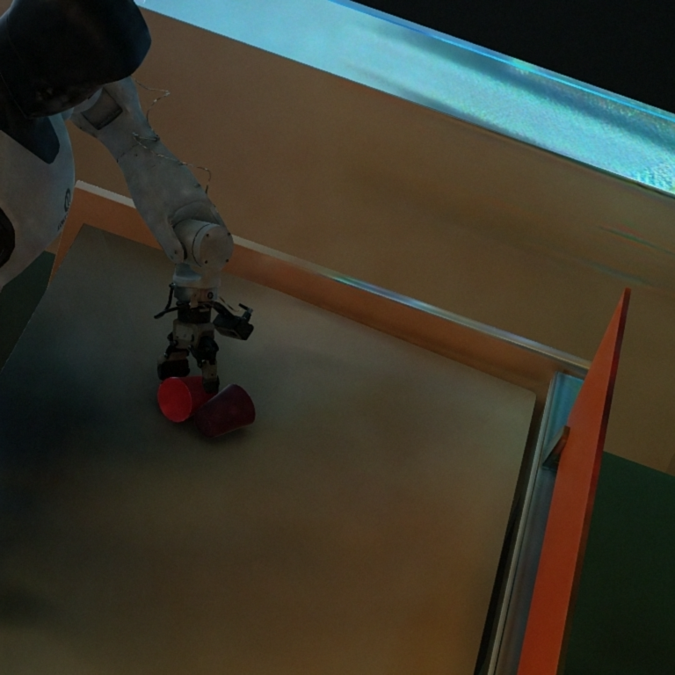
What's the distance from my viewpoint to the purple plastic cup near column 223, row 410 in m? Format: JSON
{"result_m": 4.38}
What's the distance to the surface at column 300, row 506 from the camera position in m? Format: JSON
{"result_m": 4.34}
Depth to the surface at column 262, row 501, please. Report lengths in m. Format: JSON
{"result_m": 4.32}
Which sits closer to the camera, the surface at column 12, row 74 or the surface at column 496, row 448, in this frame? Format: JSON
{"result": "surface at column 12, row 74"}
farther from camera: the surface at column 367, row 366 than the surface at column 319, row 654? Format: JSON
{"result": true}
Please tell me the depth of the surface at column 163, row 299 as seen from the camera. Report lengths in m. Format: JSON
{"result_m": 4.68}
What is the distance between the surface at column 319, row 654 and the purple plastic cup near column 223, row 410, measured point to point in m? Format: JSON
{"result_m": 0.52}
